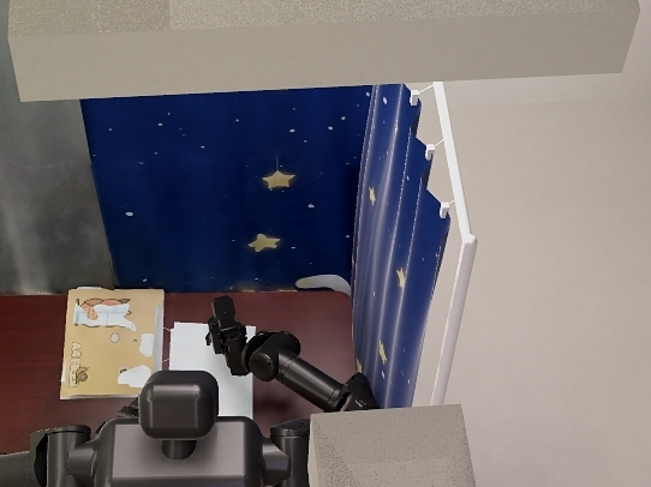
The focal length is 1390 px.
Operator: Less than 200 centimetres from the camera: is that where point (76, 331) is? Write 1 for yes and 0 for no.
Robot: 0
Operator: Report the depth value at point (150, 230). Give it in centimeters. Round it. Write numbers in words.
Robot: Three hundred thirty-eight centimetres.
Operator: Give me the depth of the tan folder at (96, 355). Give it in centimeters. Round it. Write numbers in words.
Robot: Three hundred forty-five centimetres.
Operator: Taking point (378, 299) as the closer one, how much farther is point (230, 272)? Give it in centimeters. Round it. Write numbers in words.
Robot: Fifty-seven centimetres.
